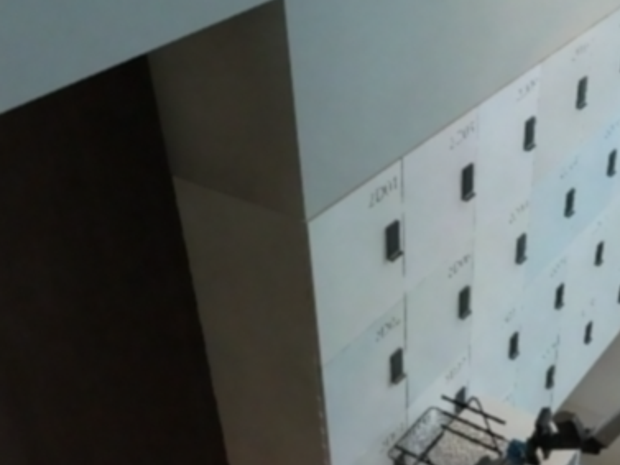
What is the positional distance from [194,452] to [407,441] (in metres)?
0.687

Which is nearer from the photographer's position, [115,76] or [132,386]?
[115,76]

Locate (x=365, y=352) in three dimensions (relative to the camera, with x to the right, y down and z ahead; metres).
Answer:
(0.154, 0.334, 2.243)

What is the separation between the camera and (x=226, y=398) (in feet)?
8.180

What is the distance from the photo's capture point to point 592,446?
7.844 feet

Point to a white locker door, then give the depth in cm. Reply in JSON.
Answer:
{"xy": [433, 321], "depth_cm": 251.8}

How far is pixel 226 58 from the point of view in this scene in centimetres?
179.2

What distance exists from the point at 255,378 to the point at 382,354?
371 millimetres

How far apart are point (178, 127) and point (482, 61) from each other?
877mm

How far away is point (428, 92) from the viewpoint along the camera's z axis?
83.61 inches

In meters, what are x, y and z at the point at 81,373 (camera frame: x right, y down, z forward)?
(-0.593, 0.367, 2.068)

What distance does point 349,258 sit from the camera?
2044 mm

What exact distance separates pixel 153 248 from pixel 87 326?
0.882 feet

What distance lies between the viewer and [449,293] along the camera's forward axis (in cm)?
255.2

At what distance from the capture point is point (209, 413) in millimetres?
2532

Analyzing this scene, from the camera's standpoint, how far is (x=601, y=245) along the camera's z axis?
356.3 cm

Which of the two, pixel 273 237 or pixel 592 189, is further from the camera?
pixel 592 189

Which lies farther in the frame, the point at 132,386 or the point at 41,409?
the point at 132,386
